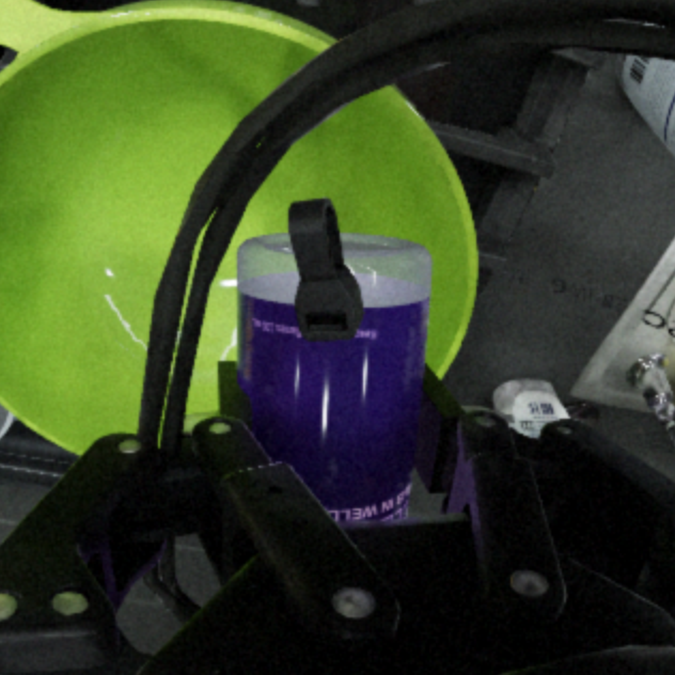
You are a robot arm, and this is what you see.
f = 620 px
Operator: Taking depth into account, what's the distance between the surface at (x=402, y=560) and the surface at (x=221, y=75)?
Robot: 191 mm.
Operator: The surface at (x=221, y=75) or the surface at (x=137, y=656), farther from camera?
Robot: The surface at (x=221, y=75).
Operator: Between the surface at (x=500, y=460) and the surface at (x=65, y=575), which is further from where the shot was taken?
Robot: The surface at (x=500, y=460).
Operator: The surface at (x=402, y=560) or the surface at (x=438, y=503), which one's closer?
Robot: The surface at (x=402, y=560).
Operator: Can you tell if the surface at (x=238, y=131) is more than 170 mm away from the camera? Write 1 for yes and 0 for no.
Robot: 0
